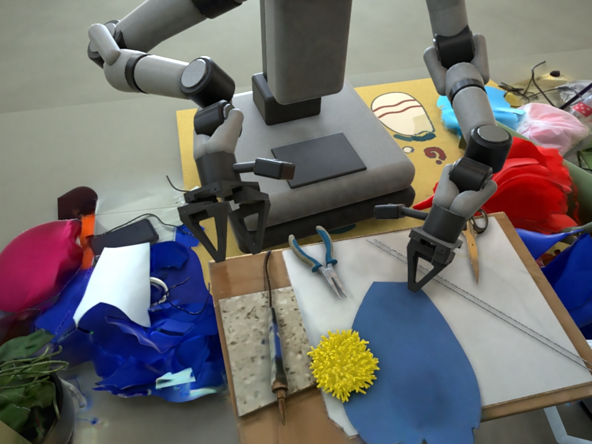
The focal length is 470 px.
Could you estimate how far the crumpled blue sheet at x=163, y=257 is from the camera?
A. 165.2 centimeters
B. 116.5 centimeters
B. 116.5 centimeters
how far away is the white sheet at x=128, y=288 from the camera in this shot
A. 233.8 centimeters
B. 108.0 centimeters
B. 108.0 centimeters
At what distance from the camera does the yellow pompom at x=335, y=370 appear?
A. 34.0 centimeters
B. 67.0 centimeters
B. 67.0 centimeters
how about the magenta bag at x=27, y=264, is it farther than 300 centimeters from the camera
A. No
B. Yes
A. No
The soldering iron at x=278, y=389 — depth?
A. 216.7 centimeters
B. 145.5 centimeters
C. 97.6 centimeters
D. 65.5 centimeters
D. 65.5 centimeters
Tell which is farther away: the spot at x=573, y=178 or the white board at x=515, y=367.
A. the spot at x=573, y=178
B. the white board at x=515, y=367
A. the spot at x=573, y=178
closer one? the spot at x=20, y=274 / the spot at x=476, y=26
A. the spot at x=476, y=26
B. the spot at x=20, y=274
B. the spot at x=20, y=274
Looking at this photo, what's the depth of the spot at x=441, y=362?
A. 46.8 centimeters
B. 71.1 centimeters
B. 71.1 centimeters
